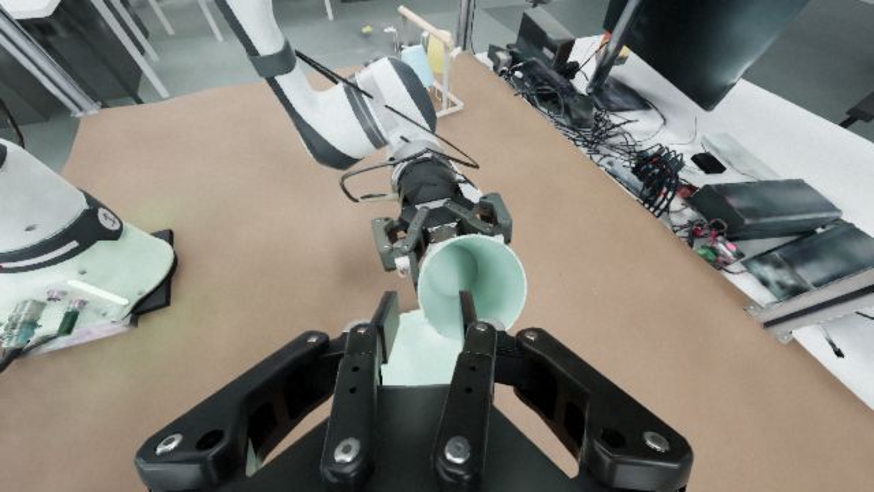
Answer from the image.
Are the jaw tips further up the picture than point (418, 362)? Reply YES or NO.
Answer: YES.
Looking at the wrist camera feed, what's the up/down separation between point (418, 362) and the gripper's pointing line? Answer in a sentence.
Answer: Seen from the wrist camera, point (418, 362) sits off the gripper axis vertically, at 214 mm down.
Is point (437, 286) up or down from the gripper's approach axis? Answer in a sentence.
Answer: To aim directly at point (437, 286), the end effector must shift, in its own frame, down.
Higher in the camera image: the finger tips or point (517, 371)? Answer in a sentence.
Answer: The finger tips are higher in the camera image.
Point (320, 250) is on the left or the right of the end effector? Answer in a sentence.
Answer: From the hand's current position, point (320, 250) is to the left.
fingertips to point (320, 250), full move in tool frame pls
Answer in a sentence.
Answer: Measured from the fingertips in the end effector's frame, point (320, 250) lies 227 mm to the left, 84 mm down and 364 mm forward.
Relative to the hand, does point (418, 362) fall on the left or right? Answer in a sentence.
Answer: To grasp point (418, 362), the jaws have to slide left.
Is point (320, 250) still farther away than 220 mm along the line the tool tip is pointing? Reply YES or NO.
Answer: YES.
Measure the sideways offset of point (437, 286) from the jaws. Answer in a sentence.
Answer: The left/right displacement of point (437, 286) relative to the tool tip is 3 mm to the right.
